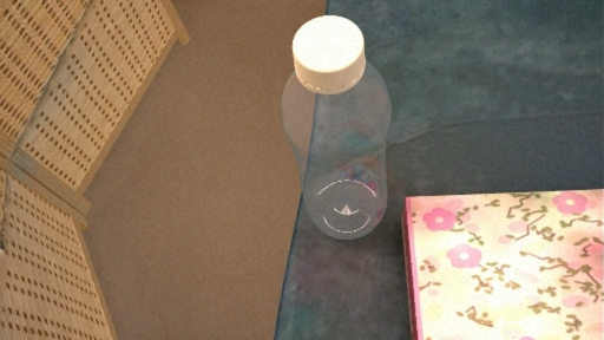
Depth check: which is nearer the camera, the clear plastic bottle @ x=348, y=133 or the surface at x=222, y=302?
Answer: The clear plastic bottle @ x=348, y=133
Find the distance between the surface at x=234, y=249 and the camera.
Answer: 114.9cm
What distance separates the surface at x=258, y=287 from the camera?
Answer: 110.6cm
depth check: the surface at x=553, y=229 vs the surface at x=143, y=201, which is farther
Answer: The surface at x=143, y=201
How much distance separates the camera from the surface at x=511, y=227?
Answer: 30.7cm
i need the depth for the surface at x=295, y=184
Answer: 120.2cm
